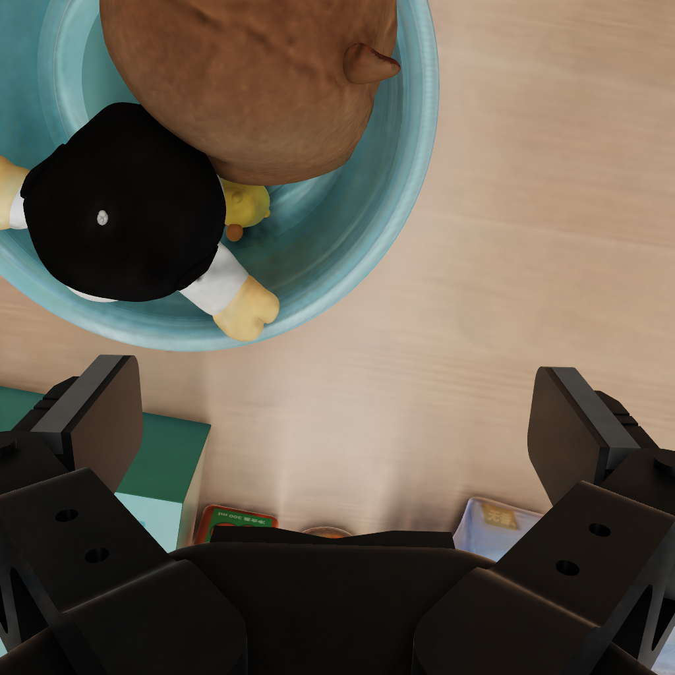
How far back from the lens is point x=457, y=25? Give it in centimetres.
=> 37.7 centimetres
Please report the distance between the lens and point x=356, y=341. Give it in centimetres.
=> 44.8 centimetres
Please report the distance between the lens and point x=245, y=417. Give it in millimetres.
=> 469 millimetres
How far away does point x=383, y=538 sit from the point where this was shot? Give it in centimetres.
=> 8.7 centimetres
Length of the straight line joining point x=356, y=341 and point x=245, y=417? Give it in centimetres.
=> 9.5 centimetres
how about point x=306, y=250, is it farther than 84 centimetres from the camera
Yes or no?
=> no
